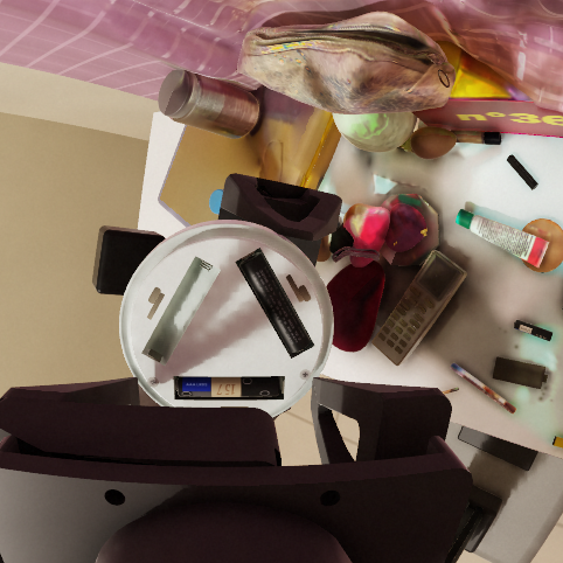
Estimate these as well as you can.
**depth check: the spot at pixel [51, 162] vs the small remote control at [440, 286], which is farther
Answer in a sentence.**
For the spot at pixel [51, 162] versus the small remote control at [440, 286], the deeper object is the spot at pixel [51, 162].

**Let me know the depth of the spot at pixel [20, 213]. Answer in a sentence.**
The range from the camera to the spot at pixel [20, 213] is 1266 millimetres.

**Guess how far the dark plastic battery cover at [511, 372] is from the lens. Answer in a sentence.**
The dark plastic battery cover at [511, 372] appears at a camera distance of 433 millimetres.

